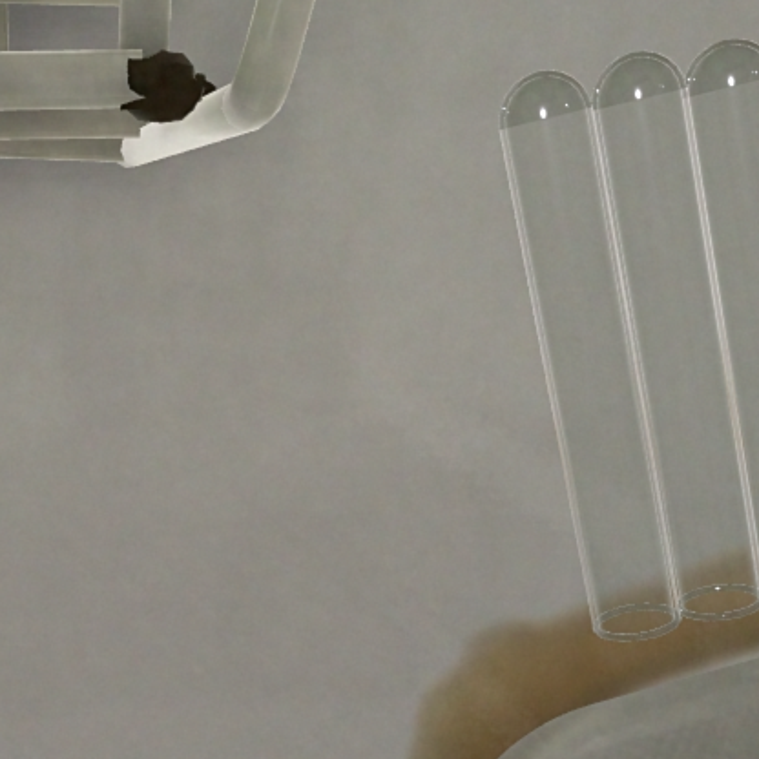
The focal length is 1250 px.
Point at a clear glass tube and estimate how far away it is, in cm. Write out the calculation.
Position in the image: (606, 453)
Endpoints: (537, 71), (636, 640)
Span in the image = sqrt((636 - 537)^2 + (640 - 71)^2) = 578 px
True span: about 7.2 cm
Depth = focal length * true span / span in the image = 1250 * 7.2 / 578 = 15.6 cm
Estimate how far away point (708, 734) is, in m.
0.173
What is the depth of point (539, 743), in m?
0.172
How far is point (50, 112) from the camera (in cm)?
11.3
